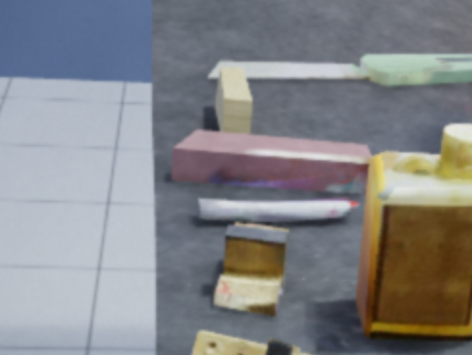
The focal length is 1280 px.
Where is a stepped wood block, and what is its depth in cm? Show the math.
Location: (245, 280)
Endpoints: (246, 310), (261, 224)
Size in the image = sqrt((261 - 246)**2 + (310 - 224)**2) = 87 px
True size ~ 6.2 cm
Distance = focal length * true size / size in the image = 1280 * 6.2 / 87 = 91.2 cm
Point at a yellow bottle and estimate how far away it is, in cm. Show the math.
Location: (422, 247)
Endpoints: (415, 339), (431, 154)
Size in the image = sqrt((431 - 415)**2 + (339 - 154)**2) = 186 px
True size ~ 13.0 cm
Distance = focal length * true size / size in the image = 1280 * 13.0 / 186 = 89.5 cm
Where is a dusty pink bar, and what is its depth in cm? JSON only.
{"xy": [239, 168], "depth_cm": 107.1}
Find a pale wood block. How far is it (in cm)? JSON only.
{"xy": [234, 120], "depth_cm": 114.1}
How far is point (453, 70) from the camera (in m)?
1.356
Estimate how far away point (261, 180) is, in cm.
107.6
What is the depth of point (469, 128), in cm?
86.0
